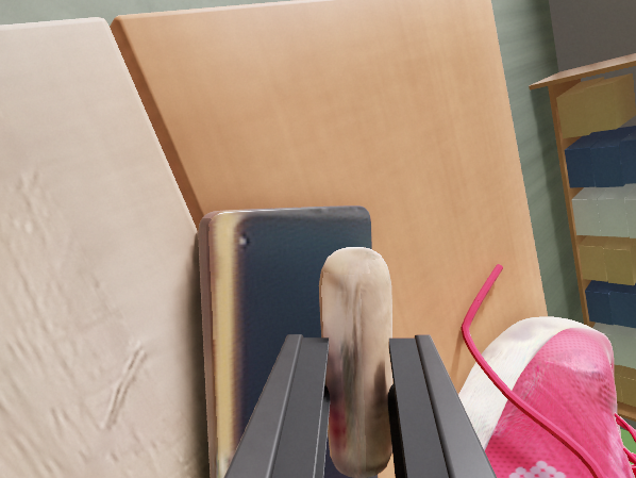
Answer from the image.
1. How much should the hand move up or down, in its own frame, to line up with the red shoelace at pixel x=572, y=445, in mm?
Down 82 mm.
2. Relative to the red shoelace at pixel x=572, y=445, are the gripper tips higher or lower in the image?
Higher.
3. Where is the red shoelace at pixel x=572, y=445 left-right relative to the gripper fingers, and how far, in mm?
Right 103 mm.
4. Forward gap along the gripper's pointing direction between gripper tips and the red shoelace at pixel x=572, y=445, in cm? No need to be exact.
5 cm.
